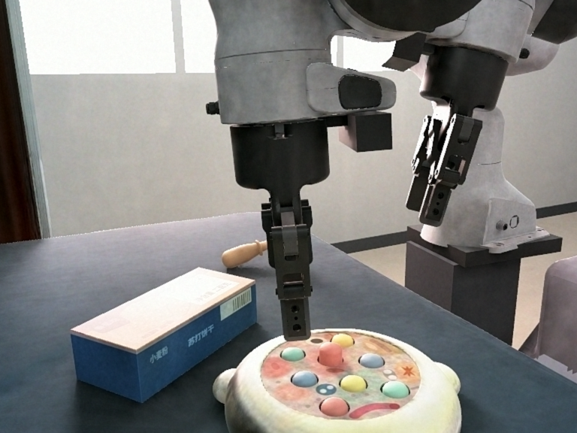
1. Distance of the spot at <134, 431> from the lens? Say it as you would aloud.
Four hundred forty-one millimetres.
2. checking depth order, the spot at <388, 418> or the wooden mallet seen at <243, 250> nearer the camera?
The spot at <388, 418>.
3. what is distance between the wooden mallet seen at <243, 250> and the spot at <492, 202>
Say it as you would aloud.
Four hundred fourteen millimetres.
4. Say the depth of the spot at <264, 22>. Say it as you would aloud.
Three hundred thirty-five millimetres.
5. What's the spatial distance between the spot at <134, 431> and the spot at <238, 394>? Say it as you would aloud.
One hundred five millimetres.
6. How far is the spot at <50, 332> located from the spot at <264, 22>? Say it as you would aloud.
Four hundred eighty-two millimetres.
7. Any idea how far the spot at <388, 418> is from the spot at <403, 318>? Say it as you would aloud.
Two hundred seventy-nine millimetres.
